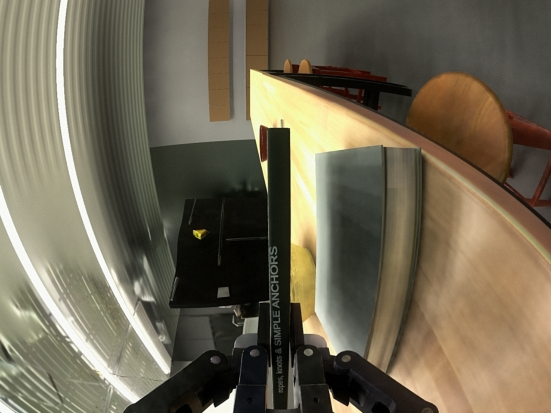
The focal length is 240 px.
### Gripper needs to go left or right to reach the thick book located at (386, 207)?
right

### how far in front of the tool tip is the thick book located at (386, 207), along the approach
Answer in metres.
0.019 m

